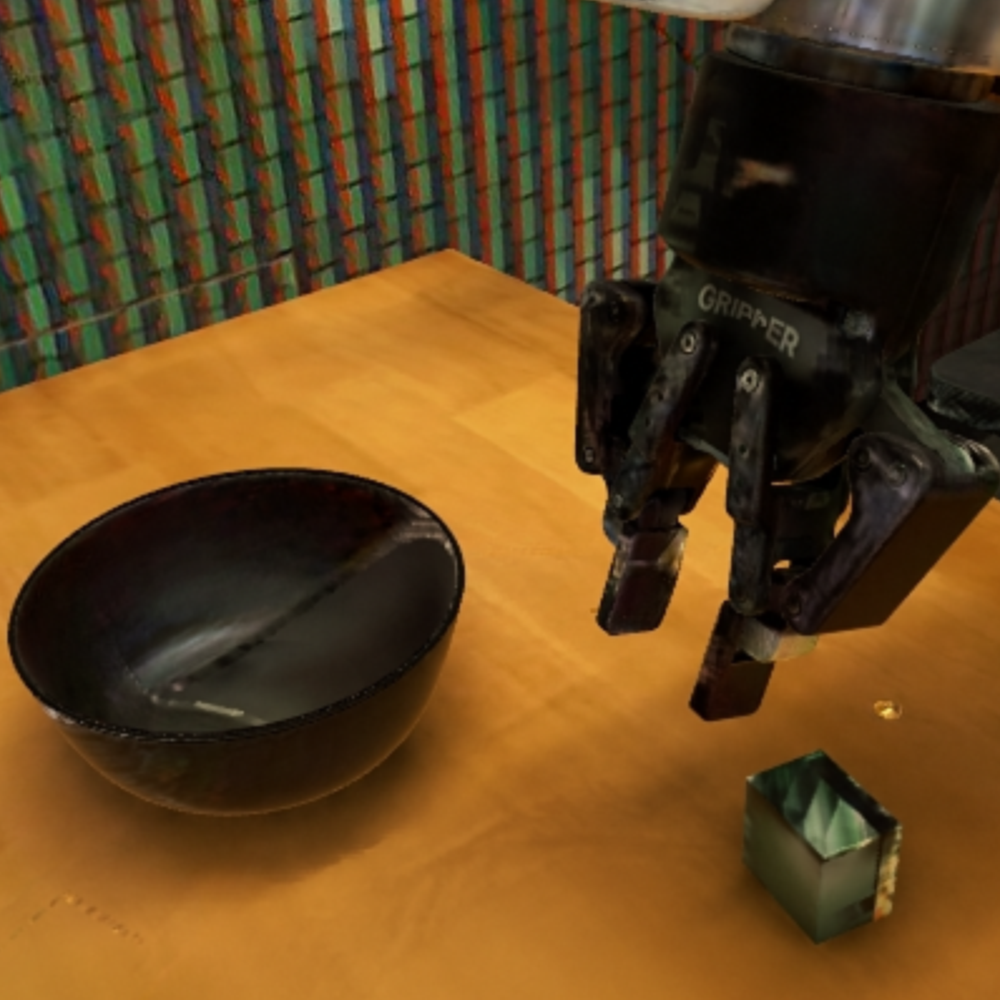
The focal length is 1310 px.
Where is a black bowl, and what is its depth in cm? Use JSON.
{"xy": [337, 654], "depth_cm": 54.0}
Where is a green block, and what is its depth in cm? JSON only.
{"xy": [805, 810], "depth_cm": 39.3}
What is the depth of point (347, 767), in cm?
44.5
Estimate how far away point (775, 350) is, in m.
0.33
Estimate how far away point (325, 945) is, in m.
0.42
